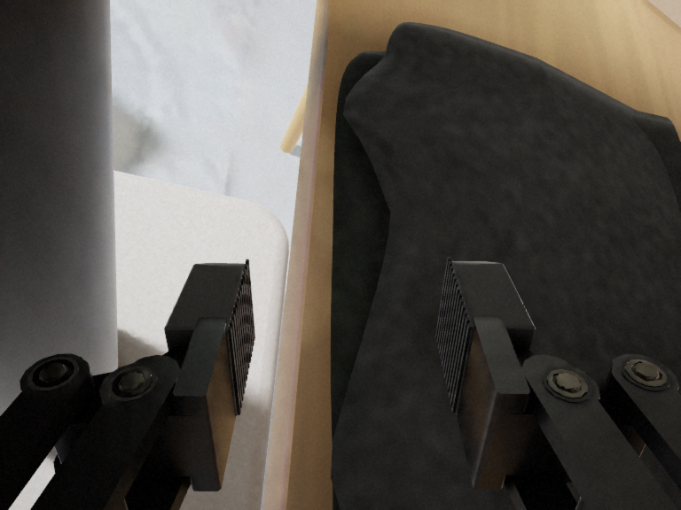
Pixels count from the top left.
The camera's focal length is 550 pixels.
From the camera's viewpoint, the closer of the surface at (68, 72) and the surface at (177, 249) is the surface at (68, 72).
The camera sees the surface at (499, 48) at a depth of 176mm.
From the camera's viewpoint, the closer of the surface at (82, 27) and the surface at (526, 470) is the surface at (526, 470).
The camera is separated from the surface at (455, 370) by 82mm.
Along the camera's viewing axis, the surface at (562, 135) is 165mm out.
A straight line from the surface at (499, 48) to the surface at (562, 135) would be 36mm long.
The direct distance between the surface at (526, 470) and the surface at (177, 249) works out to 590mm.
